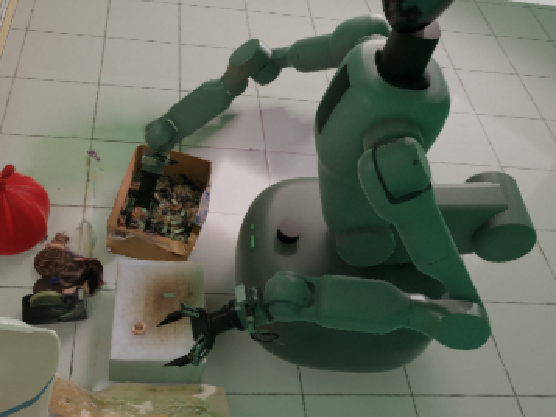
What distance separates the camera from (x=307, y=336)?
5.289ft

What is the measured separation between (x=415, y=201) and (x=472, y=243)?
49.6cm

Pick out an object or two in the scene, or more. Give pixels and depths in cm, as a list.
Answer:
- cardboard box (179,251): 185.3 cm
- red bag (17,217): 173.6 cm

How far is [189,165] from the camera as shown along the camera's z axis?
81.82 inches

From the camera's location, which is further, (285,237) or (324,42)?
(285,237)

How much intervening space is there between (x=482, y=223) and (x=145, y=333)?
34.05 inches

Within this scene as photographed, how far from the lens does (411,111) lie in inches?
50.30

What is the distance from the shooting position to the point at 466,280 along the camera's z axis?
1.330 m

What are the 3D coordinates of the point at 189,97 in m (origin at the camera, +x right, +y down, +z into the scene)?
(-0.246, -0.309, 1.792)

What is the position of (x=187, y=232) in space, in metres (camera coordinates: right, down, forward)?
(-0.275, 0.074, 1.979)

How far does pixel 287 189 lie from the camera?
6.069ft

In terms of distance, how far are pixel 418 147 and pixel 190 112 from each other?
77.5cm

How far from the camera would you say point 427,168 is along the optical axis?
1239mm

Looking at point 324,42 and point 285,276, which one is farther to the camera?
point 324,42

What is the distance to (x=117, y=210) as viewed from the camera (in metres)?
1.919

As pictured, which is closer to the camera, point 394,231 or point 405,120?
point 405,120

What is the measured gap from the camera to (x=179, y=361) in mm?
1367

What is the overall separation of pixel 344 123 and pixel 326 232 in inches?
19.30
